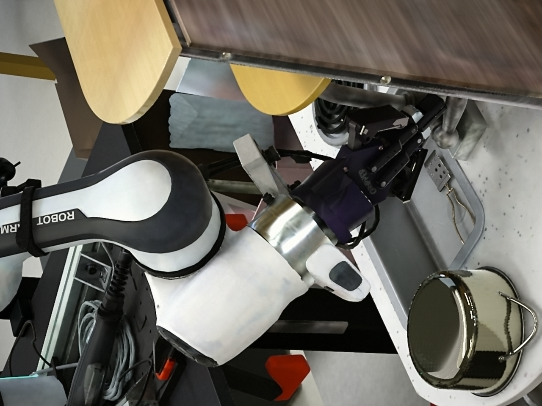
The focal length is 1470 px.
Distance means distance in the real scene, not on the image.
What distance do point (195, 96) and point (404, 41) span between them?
51.34 inches

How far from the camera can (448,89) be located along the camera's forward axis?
1.338 m

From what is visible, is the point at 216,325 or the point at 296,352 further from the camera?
the point at 296,352

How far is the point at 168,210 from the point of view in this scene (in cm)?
134.8

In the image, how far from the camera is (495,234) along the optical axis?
1.480m

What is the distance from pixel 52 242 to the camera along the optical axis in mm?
1392

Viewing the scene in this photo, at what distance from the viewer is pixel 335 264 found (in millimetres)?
1409

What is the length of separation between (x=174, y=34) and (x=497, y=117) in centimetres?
43.1

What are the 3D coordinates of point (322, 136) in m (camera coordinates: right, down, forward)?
(0.063, -0.080, 1.779)

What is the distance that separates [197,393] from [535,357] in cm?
47.9

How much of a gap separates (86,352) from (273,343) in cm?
25.5

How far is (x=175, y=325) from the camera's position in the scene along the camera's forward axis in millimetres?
1392

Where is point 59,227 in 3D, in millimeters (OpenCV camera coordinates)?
(-200, 23, 1385)

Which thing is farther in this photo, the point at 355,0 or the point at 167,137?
the point at 167,137

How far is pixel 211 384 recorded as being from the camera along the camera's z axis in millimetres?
1705

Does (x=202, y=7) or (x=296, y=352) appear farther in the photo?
(x=296, y=352)

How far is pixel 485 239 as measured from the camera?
1495 mm
